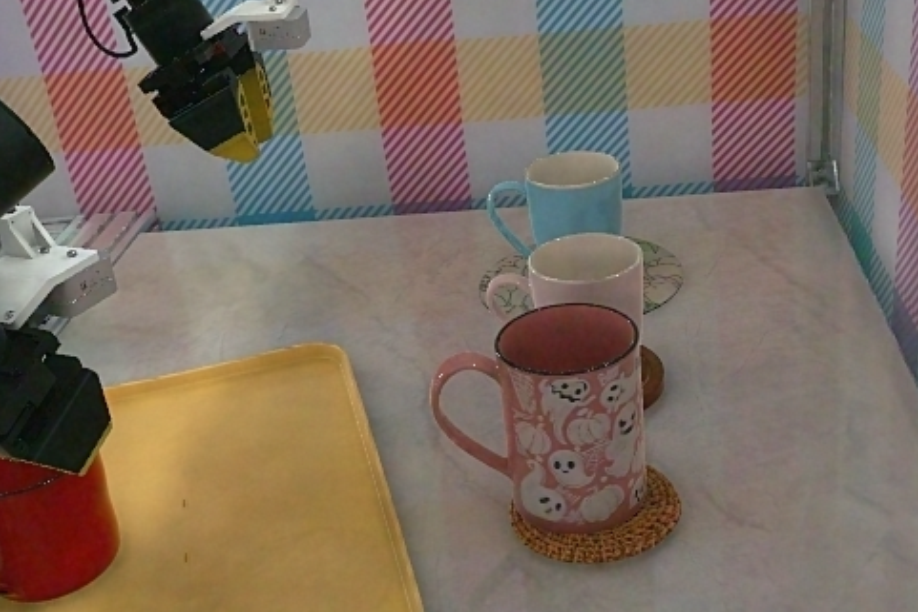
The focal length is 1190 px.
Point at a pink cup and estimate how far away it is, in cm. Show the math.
Position in the image: (571, 471)
Endpoints: (532, 311), (542, 529)
Apparent span = √((542 − 532)² + (529 − 311)²) = 218 px
Physical span ≈ 13.7 cm
Depth = focal length × physical span ÷ apparent span = 1190 × 13.7 ÷ 218 = 74.8 cm
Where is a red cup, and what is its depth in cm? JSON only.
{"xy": [44, 530], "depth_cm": 70.5}
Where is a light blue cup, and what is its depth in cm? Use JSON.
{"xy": [556, 206], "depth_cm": 99.0}
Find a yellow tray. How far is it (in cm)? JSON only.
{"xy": [235, 567], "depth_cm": 74.2}
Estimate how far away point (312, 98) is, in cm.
125.2
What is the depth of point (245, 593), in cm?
71.9
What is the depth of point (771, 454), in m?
0.800
